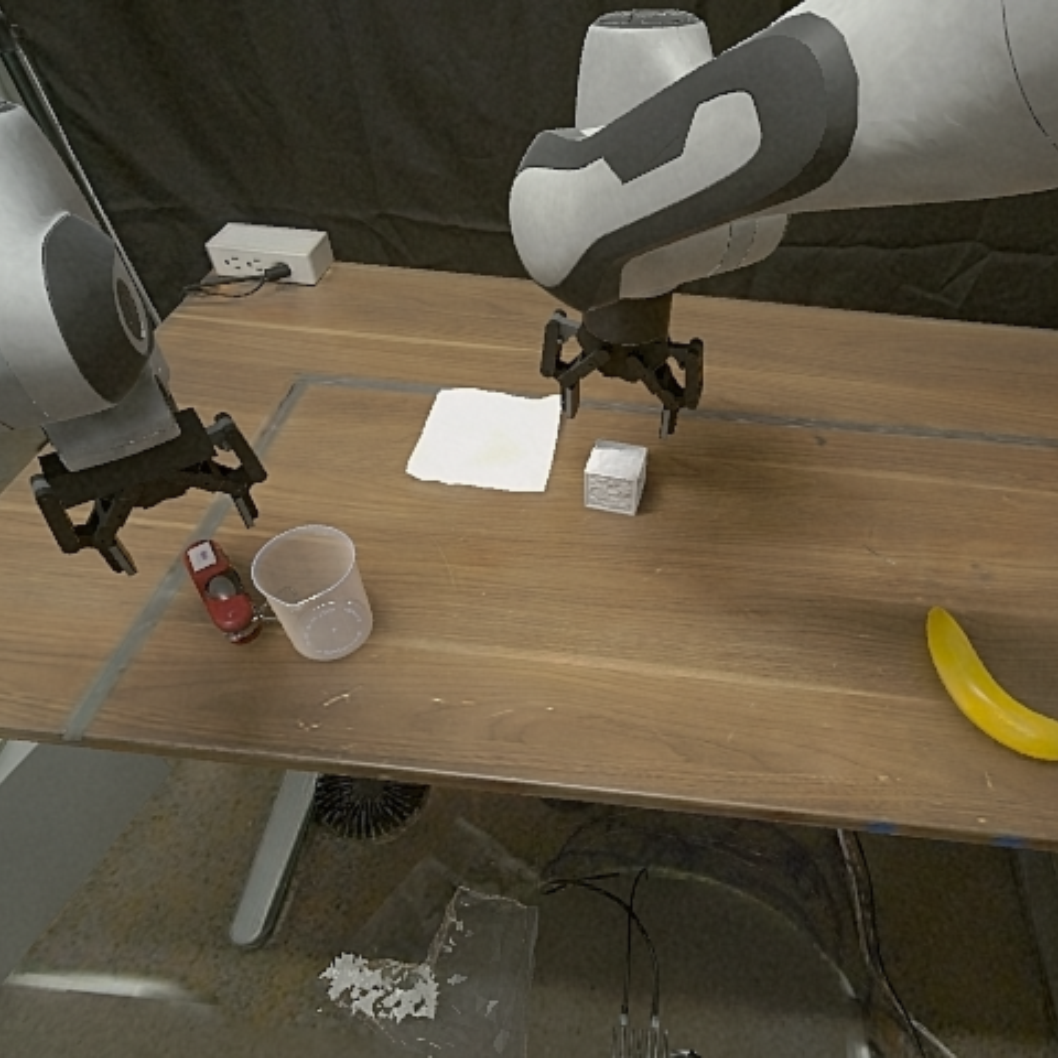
**From the camera, how far is the clear measuring cup at pixel column 303, row 558? Round it. Don't use digits.**
sixty-four centimetres

**Edge to edge, how wide is the clear measuring cup at pixel column 303, row 558? Round it. Don't use digits.**
seven centimetres

**Planning a pinch grasp: is the white tissue at pixel column 501, row 430 narrower than the 6.2 centimetres finger gap?**
no

**What's the range from the camera to the white power strip at pixel column 285, row 258? Round it. Don't use digits.**
one hundred centimetres

**Let me know the depth of the cube at pixel column 609, row 477. Round it. Don't use digits.**
seventy-four centimetres

**How far is it from the white tissue at pixel column 501, row 430 over to the clear measuring cup at pixel column 303, row 558? Round it. Don't use digits.**
twenty-nine centimetres

**Which one's further back, the yellow banana at pixel column 964, row 686 or the white tissue at pixel column 501, row 430?**
the white tissue

